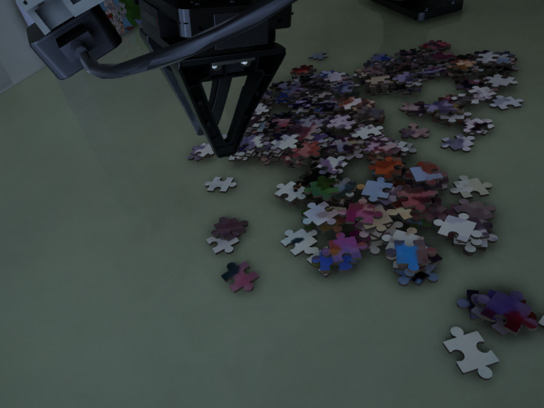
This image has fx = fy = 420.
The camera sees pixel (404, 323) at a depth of 8.7 inches.
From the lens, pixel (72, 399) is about 8.6 inches away.
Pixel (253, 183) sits 13.4 inches from the camera.
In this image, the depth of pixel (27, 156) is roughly 17.7 inches.
